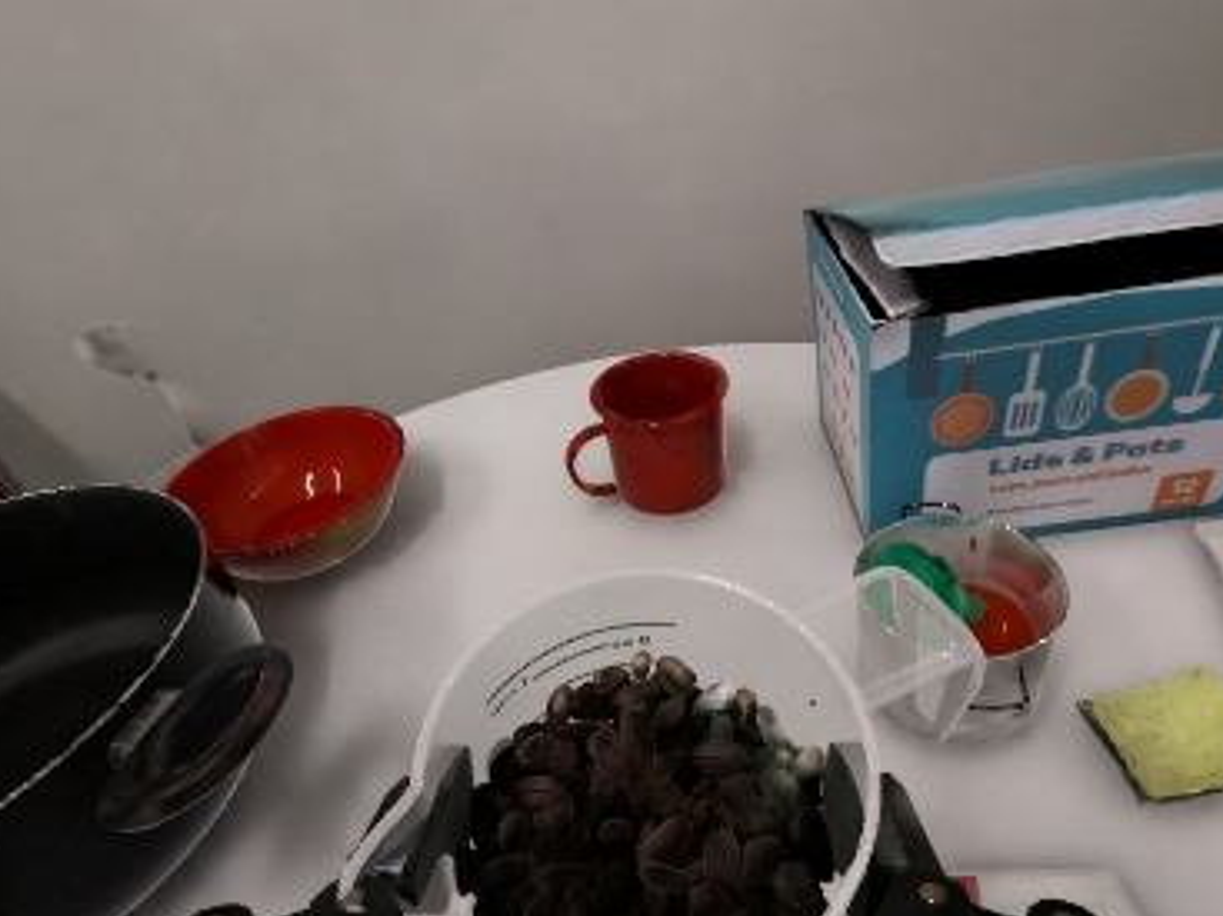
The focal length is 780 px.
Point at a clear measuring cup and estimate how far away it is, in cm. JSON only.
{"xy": [854, 634], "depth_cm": 15.5}
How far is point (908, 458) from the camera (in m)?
0.428
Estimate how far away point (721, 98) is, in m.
0.771
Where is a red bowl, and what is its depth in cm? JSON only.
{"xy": [274, 514], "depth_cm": 57.5}
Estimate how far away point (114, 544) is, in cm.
46.6
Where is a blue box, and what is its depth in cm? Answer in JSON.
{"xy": [1164, 278], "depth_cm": 37.6}
